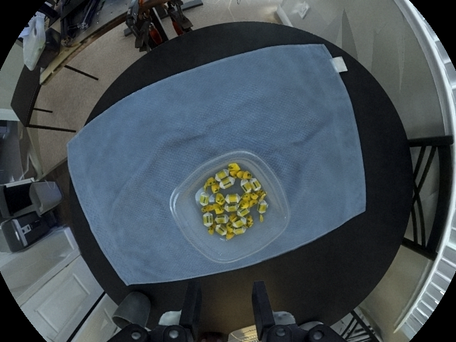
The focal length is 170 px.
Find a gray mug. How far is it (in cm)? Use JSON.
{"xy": [132, 314], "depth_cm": 26.2}
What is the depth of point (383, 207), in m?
0.324
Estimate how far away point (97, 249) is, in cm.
32.7
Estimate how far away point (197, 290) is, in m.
0.085
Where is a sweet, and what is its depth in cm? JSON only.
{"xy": [243, 204], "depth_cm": 29.6}
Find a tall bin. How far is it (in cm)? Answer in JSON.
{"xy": [49, 224], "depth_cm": 94.5}
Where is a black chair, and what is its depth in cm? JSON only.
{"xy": [417, 140], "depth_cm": 30.2}
